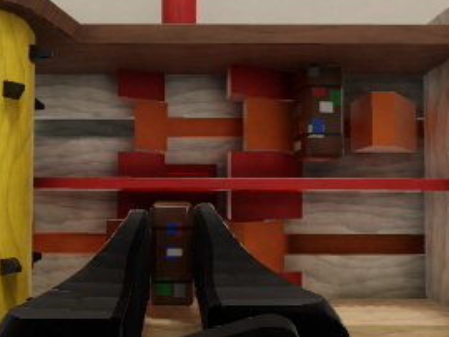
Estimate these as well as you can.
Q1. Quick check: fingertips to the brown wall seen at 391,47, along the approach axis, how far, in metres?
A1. The axial distance from the jaws to the brown wall seen at 391,47 is 0.028 metres.

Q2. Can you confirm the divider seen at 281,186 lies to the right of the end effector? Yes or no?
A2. Yes.

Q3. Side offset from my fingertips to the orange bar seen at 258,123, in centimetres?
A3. In the left-right direction, the orange bar seen at 258,123 is displaced from the claw by 3.3 centimetres right.

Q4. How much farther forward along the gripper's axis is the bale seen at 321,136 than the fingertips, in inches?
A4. To be level with the bale seen at 321,136, the gripper must still advance 1.0 inches.

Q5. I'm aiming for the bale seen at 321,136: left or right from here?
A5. To grasp the bale seen at 321,136, the jaws have to slide right.

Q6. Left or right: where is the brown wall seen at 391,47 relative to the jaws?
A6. Relative to my fingers, the brown wall seen at 391,47 is on my right.

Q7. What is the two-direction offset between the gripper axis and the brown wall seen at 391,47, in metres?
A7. In gripper coordinates, pointing the fingers straight at the brown wall seen at 391,47 calls for a shift of 0.075 metres right and 0.057 metres up.

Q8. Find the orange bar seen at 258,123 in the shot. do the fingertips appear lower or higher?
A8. In the shot, the fingertips appear lower than the orange bar seen at 258,123.

